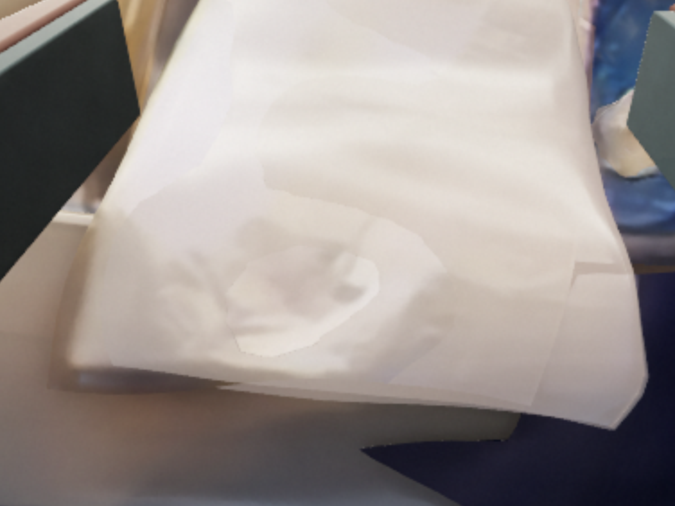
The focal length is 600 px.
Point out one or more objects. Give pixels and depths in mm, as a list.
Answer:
- white plastic bag (508, 191): 228 mm

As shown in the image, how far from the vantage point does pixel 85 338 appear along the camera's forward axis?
231 mm

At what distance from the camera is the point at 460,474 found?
0.747 ft

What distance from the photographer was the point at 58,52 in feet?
0.242

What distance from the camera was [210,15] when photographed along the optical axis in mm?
284
